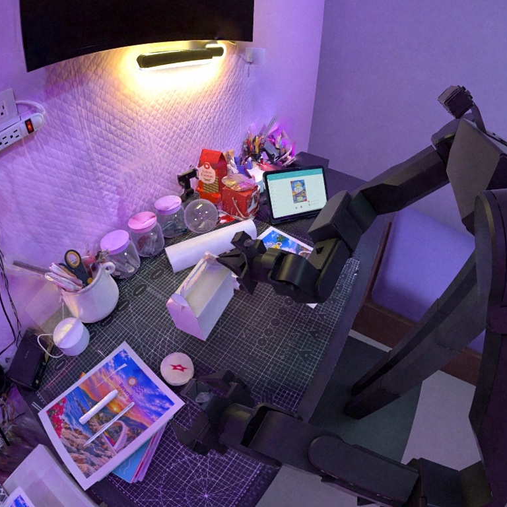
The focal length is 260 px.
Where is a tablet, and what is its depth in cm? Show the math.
Pixel: (287, 195)
Opposite edges: (289, 168), (296, 218)
Size in pixels = √((296 − 289)² + (218 − 168)²) = 50 px
True size ≈ 18.9 cm
Distance = focal length × true size ÷ size in pixels = 260 × 18.9 ÷ 50 = 98.3 cm
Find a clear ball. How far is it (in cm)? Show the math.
Pixel: (206, 215)
Opposite edges: (201, 198), (201, 233)
Size in pixels = 233 − 198 = 35 px
True size ≈ 11.5 cm
Distance = focal length × true size ÷ size in pixels = 260 × 11.5 ÷ 35 = 85.4 cm
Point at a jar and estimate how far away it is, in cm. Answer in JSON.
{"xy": [148, 243], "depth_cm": 77.1}
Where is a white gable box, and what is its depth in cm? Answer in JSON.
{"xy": [207, 294], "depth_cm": 54.3}
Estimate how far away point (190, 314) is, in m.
0.506
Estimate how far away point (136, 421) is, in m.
0.410
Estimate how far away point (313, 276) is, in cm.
49.3
